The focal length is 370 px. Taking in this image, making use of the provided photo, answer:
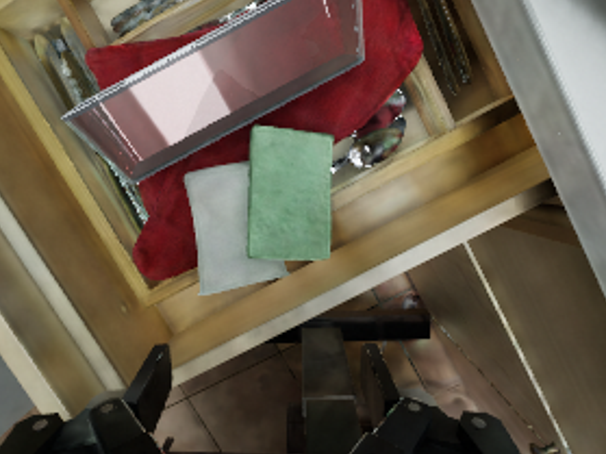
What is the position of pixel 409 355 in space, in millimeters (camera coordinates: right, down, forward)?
(320, 405, 1176)

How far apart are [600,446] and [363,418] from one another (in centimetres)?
69.0

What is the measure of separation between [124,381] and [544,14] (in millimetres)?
354

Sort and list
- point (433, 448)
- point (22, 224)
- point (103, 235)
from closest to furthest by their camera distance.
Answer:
point (433, 448), point (22, 224), point (103, 235)

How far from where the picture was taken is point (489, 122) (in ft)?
1.010

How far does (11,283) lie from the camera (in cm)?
25.3

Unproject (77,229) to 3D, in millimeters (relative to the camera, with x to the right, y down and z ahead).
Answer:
(-215, 3, 332)

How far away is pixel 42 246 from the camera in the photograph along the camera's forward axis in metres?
0.280

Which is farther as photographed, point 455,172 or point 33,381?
point 455,172

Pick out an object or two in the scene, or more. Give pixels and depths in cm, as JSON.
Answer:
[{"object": "green sponge", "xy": [287, 220], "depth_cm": 29.6}, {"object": "whitish rectangular block", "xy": [229, 192], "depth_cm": 30.0}, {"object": "clear plastic container", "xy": [146, 127], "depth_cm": 25.1}]

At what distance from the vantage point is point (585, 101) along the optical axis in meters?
0.173

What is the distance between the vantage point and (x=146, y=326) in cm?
35.8

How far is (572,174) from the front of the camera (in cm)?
19.5

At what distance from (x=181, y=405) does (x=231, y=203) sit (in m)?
1.142

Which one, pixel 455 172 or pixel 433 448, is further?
pixel 455 172

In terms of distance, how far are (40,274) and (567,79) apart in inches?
13.89

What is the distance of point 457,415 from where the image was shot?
120.9 cm

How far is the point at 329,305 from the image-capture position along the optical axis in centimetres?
28.0
